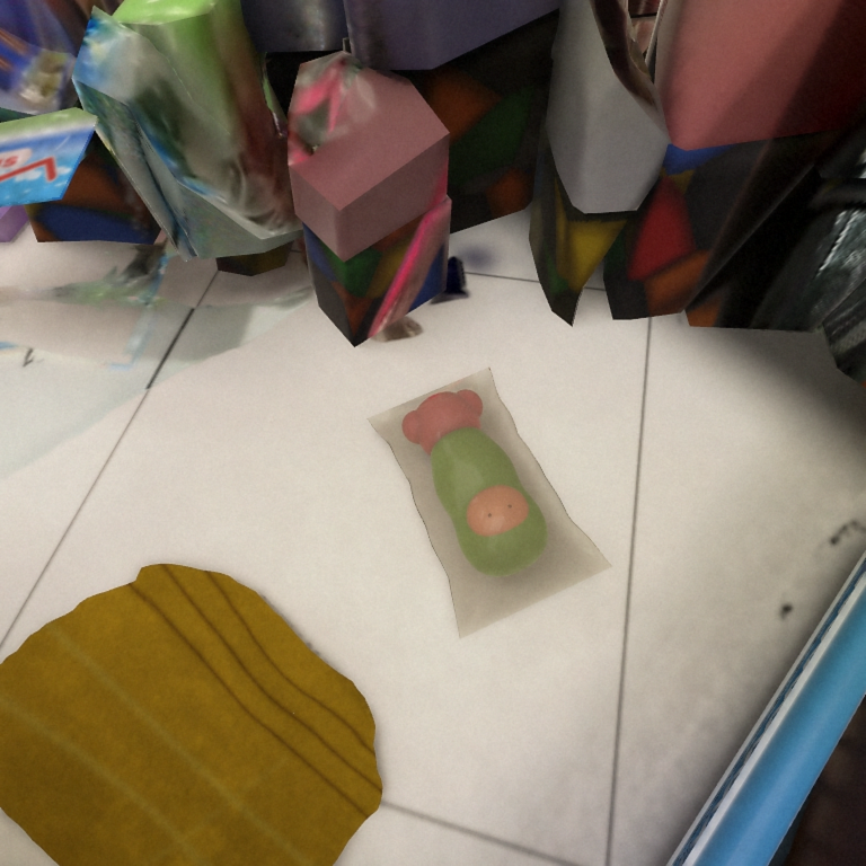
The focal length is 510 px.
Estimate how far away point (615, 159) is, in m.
0.31
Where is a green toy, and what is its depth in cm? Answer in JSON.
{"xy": [535, 548], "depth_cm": 29.3}
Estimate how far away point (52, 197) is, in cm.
27.7
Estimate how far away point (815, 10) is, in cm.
24.1
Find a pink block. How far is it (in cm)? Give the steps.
Pixel: (344, 126)
Opposite edges: (304, 62), (404, 225)
Size in the image = √((404 − 304)² + (225 − 62)²) = 191 px
Actual size ≈ 12.0 cm
Distance from the camera = focal length × actual size / size in the image = 510 × 12.0 / 191 = 32.0 cm
